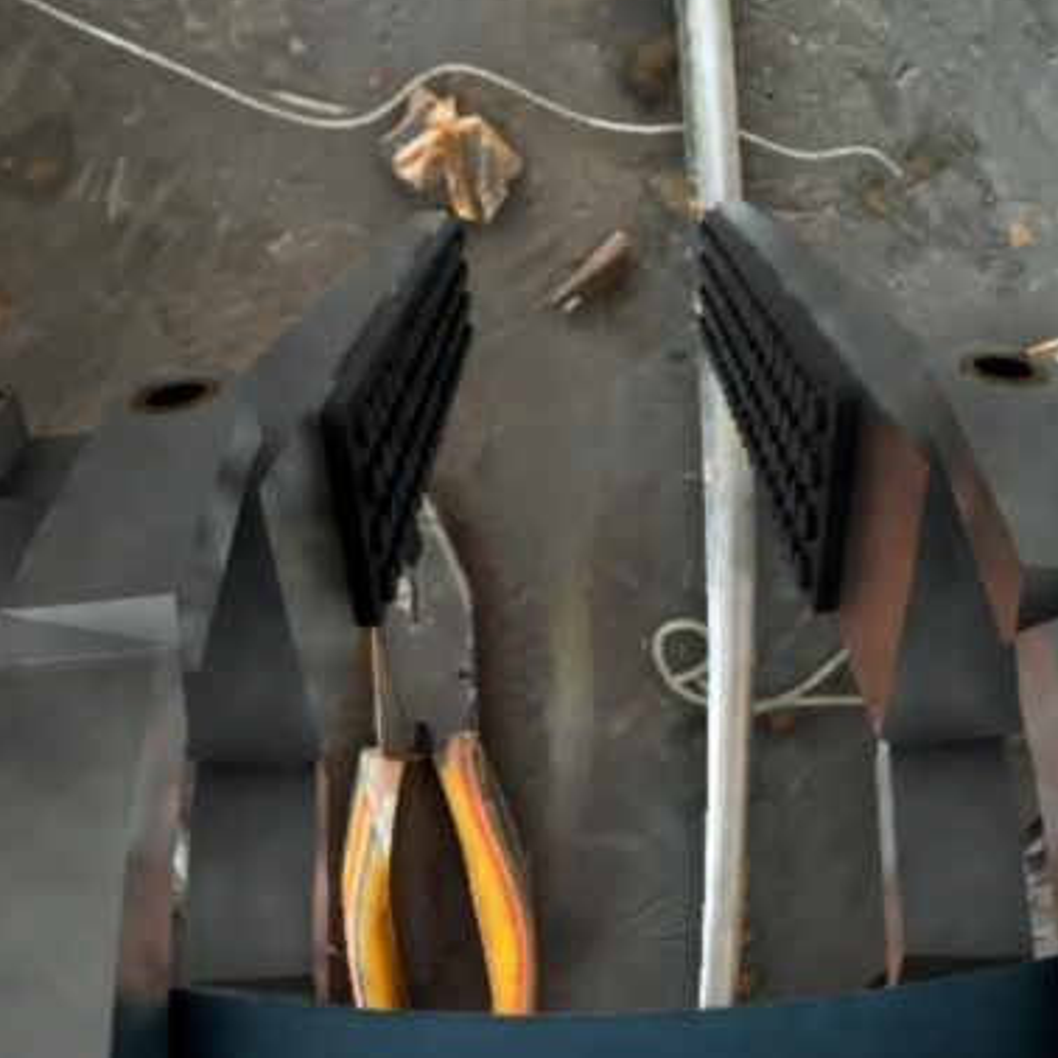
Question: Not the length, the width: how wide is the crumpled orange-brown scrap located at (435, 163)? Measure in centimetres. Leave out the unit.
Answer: 3.2

